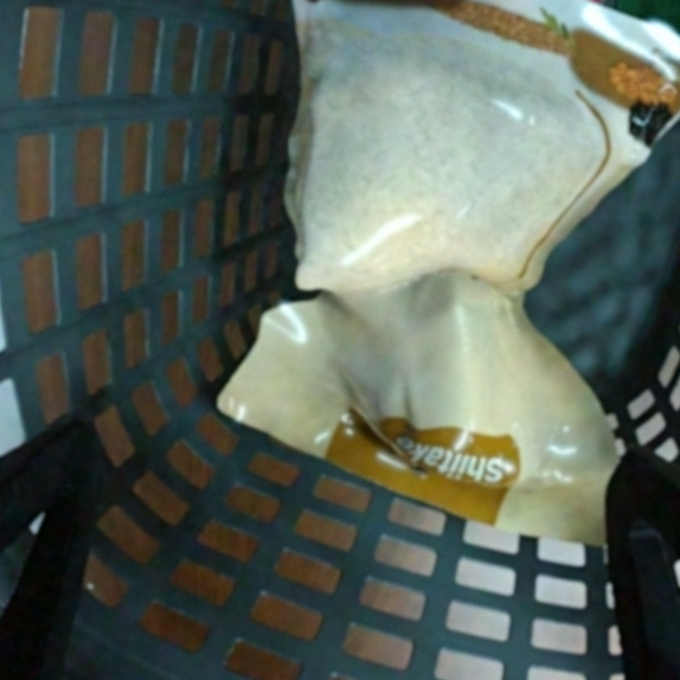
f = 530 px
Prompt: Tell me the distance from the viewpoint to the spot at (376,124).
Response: 12.1cm

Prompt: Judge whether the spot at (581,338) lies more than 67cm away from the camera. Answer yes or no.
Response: No

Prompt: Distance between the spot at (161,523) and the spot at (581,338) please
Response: 24.3cm

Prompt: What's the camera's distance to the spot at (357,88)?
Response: 12.3cm

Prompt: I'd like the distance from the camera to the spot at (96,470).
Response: 9.2cm

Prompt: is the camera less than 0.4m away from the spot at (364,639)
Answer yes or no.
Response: No

